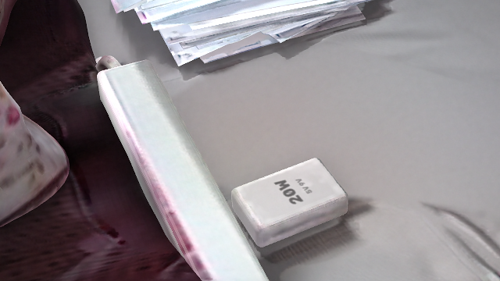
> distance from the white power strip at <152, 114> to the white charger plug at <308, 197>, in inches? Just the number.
4.4
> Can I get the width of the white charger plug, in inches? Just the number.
1.5
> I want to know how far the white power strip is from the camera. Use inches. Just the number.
22.9
